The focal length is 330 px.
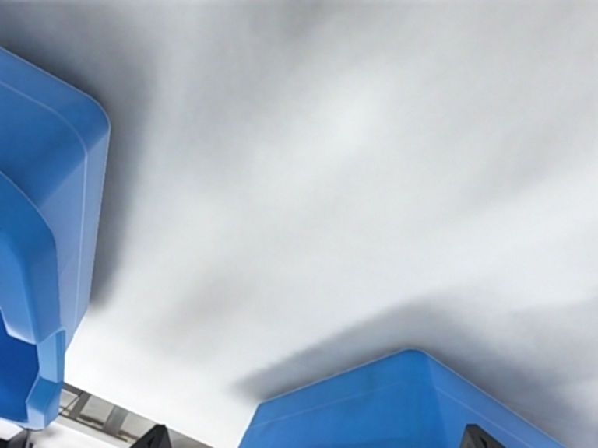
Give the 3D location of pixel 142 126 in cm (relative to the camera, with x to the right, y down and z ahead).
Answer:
(-6.7, -4.2, 14.2)

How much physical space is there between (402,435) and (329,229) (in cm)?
10.9

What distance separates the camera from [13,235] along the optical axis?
0.077m

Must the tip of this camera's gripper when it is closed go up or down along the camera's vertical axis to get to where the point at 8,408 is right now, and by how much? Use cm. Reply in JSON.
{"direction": "down", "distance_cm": 5.8}

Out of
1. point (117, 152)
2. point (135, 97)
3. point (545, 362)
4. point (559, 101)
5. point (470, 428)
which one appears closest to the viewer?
point (470, 428)

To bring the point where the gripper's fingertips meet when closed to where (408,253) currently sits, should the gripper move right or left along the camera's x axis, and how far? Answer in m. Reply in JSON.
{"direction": "right", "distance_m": 0.048}

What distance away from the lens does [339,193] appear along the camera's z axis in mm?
145

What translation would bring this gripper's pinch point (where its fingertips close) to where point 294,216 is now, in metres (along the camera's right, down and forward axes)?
(-0.007, -0.064, 0.056)

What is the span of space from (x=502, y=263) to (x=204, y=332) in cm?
20.3

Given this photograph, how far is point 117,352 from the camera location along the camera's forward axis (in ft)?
1.010

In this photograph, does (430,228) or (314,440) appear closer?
(430,228)

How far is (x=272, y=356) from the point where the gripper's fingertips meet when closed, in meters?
0.160

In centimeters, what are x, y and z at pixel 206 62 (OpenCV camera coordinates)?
(-3.3, -5.8, 11.9)

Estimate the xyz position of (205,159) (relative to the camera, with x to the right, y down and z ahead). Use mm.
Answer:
(-41, -29, 147)

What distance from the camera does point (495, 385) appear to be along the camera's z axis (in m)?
0.224

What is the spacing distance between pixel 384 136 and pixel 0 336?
0.281 m

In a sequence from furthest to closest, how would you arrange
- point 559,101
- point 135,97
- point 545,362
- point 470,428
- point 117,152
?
point 545,362 → point 117,152 → point 135,97 → point 559,101 → point 470,428

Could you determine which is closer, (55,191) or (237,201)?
(55,191)

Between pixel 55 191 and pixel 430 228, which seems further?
pixel 430 228

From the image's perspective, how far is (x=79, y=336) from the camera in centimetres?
30.0

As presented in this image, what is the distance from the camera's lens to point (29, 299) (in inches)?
3.69

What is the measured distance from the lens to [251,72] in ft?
0.389

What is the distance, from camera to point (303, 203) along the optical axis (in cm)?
15.3

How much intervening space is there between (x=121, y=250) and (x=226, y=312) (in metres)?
0.078

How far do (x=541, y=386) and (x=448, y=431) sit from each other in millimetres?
94

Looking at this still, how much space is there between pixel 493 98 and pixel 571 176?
45 mm

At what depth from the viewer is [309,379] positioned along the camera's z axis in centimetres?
27.1
